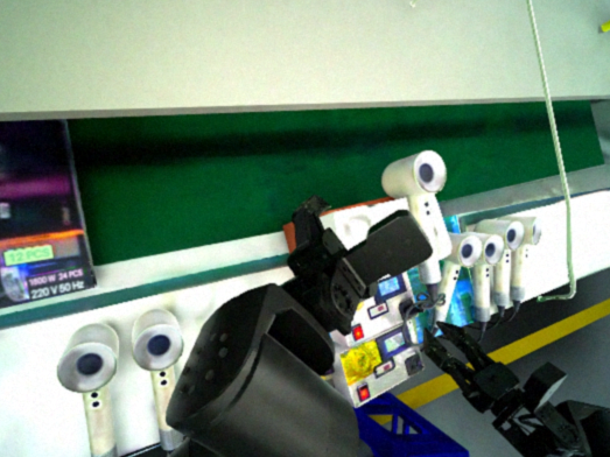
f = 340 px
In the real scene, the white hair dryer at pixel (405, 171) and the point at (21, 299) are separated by 67.4 centimetres, point to point.
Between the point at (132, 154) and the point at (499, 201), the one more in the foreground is the point at (132, 154).
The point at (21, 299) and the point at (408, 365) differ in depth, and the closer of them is the point at (21, 299).
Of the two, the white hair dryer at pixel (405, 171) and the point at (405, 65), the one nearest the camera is the point at (405, 65).
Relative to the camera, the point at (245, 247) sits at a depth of 71.7 centimetres.
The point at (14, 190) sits 52.5 centimetres from the camera.
